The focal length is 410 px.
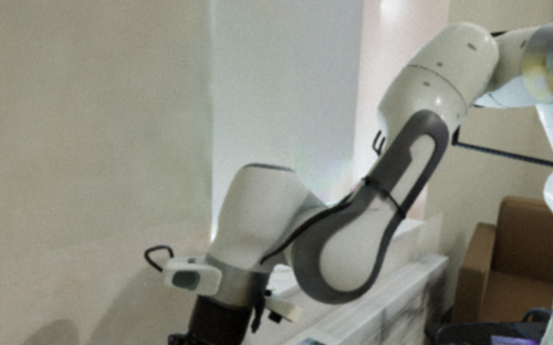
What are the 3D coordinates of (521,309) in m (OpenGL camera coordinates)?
(1.039, -0.579, -1.624)

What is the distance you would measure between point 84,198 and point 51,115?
13.6cm

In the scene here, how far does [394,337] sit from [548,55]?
1235mm

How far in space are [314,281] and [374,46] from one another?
1711 millimetres

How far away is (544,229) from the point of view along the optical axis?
6.048ft

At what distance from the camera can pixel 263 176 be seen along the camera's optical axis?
49.5 centimetres

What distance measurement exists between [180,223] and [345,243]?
479 mm

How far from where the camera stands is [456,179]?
2106 millimetres

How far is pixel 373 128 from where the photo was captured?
6.452ft

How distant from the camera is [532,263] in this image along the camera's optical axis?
188.9 centimetres

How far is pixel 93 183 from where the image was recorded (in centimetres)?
68.6

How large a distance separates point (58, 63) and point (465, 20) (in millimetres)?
1780

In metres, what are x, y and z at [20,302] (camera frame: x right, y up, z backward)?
(-0.374, -0.196, -0.627)

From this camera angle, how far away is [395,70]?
6.124 feet

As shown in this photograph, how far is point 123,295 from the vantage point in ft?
2.46

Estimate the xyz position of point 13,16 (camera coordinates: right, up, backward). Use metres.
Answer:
(-0.341, 0.203, -0.582)

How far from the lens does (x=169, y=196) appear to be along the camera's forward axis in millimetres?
797
